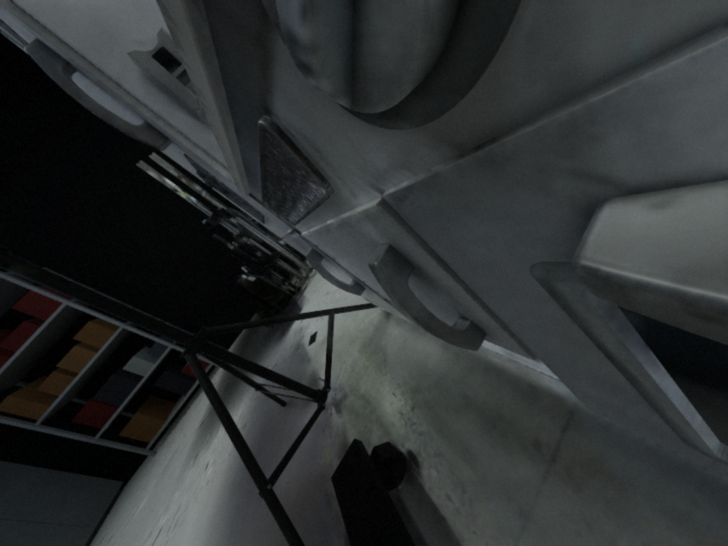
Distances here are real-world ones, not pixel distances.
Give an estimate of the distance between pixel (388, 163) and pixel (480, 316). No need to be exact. 0.12 meters
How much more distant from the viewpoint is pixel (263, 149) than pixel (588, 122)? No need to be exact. 0.09 meters
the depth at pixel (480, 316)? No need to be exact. 0.15 meters
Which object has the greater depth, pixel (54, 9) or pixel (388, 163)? pixel (54, 9)
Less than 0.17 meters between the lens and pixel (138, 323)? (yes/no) no
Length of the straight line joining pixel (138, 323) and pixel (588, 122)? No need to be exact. 0.59 meters
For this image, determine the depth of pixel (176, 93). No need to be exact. 0.23 meters
